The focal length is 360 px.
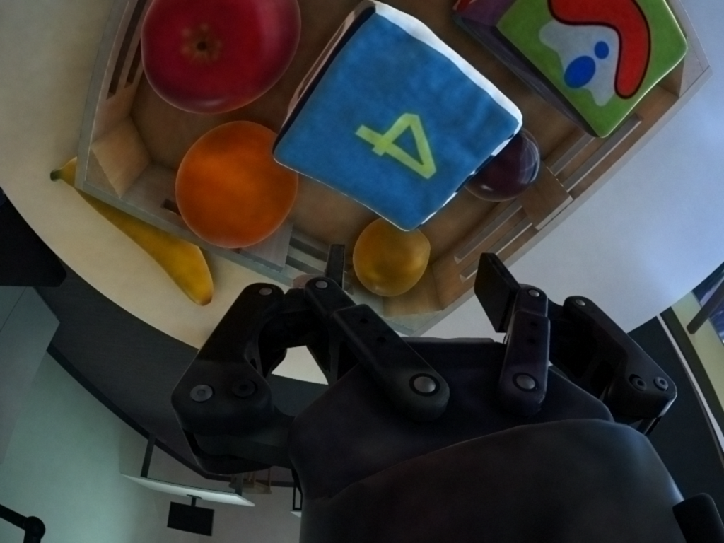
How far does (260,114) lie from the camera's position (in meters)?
0.203

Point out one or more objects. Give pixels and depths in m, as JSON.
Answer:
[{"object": "orange fruit", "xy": [217, 191], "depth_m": 0.164}, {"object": "yellow rounded fruit", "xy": [384, 271], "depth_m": 0.243}]

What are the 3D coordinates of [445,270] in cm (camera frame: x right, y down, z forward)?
(6.6, -0.1, 28.0)

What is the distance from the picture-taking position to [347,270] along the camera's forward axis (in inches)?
11.33

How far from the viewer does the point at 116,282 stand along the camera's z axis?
314 mm

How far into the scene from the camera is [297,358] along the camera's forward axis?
41.1 centimetres

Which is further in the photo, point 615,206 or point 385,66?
point 615,206

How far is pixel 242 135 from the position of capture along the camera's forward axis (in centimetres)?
17.0

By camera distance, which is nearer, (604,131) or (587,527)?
(587,527)

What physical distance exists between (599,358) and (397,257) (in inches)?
6.06

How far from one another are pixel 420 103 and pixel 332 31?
9.1cm

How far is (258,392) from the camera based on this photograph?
0.075m

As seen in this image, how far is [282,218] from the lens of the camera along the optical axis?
0.197m

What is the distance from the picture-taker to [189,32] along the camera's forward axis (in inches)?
4.22

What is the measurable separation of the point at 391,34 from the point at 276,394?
32.02 inches

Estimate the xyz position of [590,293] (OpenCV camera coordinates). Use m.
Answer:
(0.252, 0.024, 0.341)

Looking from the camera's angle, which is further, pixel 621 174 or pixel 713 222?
pixel 713 222

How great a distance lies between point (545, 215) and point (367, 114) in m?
0.139
